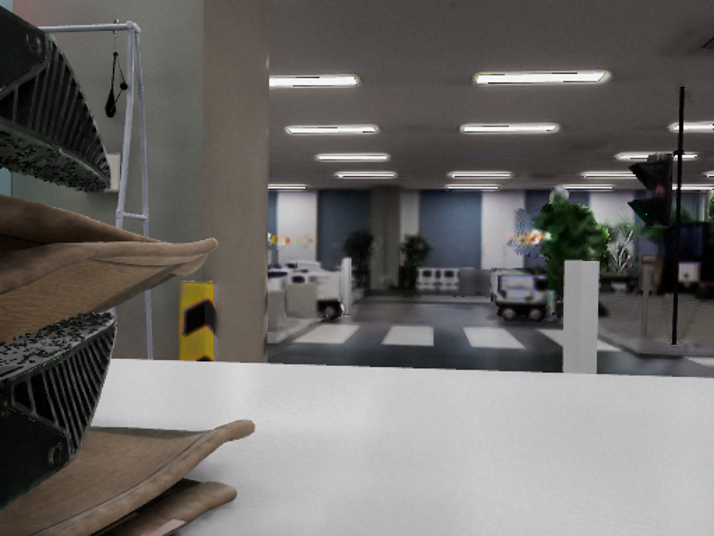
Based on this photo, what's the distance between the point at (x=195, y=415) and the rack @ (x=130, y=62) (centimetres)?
Just about 173.2 centimetres.
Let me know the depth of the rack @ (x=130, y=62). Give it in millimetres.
That's 1840 millimetres.
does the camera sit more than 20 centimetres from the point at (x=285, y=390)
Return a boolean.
True
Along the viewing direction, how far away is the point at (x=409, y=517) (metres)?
That's 0.218 metres.
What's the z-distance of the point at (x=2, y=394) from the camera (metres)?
I'd say 0.127 metres.
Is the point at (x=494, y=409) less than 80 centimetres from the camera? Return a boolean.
True
